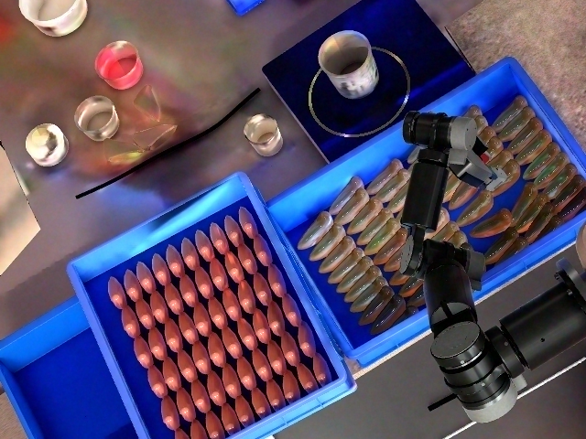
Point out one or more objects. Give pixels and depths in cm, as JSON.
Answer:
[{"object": "cylindrical container", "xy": [356, 75], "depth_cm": 462.8}, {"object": "glossy brown teardrop", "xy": [355, 272], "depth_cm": 452.4}]

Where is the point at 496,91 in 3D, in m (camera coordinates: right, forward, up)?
(0.411, 4.633, 0.258)

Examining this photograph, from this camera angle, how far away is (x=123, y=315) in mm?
4515

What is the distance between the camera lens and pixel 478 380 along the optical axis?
12.493 ft

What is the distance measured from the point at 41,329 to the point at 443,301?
1.06 m

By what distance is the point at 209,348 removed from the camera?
14.503 feet

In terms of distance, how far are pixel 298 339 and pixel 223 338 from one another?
143mm

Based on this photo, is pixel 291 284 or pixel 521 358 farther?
pixel 291 284

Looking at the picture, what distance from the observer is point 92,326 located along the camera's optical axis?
4.48m

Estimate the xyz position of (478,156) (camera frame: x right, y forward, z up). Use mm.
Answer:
(349, 4326, 118)

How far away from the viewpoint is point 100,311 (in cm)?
457.8

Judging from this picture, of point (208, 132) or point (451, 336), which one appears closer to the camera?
point (451, 336)

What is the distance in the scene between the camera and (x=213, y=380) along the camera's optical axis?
439.3cm

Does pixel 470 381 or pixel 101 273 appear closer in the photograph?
pixel 470 381

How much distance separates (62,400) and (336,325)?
60.0cm

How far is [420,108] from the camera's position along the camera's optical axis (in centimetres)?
466.3

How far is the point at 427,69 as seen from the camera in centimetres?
470.2

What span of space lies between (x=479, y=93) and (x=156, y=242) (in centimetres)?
71.6
